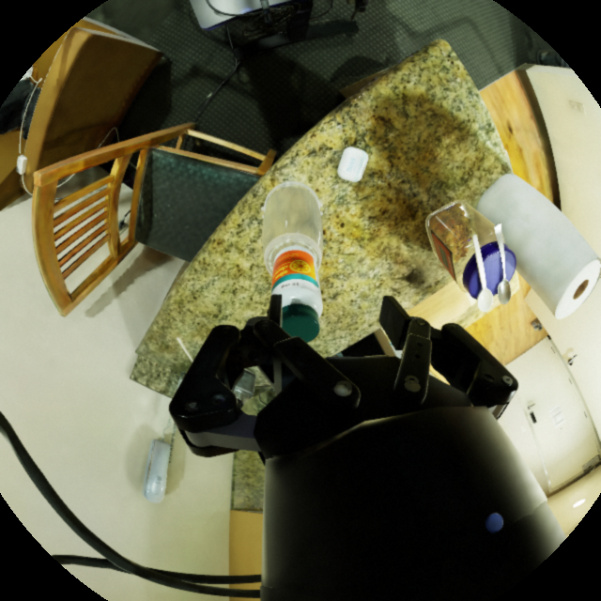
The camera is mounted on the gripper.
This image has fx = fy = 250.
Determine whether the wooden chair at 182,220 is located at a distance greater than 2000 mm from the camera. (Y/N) N
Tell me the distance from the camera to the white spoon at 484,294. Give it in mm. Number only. 357
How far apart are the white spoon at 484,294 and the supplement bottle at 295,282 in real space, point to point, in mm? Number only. 361
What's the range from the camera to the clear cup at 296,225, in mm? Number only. 282
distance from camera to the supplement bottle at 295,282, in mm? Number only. 223
